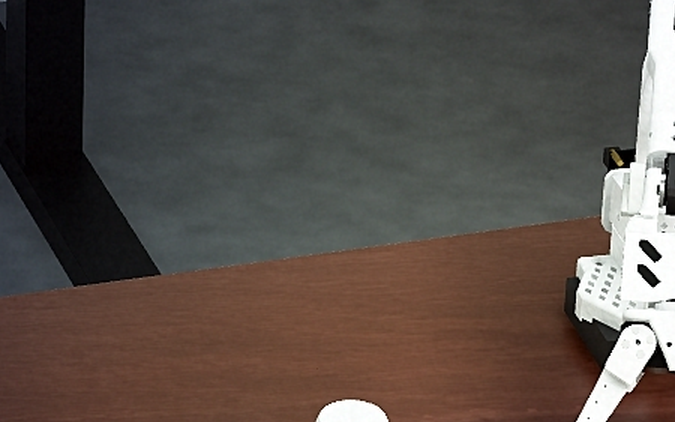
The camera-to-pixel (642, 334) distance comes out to two hundred forty-six centimetres.
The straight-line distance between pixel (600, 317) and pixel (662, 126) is twenty-four centimetres.
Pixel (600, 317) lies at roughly two hundred seventy-one centimetres from the camera.
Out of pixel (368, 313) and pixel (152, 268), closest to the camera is pixel (368, 313).
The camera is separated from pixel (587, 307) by two hundred seventy-one centimetres.
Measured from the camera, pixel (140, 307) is two hundred seventy-five centimetres away.
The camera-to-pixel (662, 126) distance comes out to two hundred fifty centimetres.
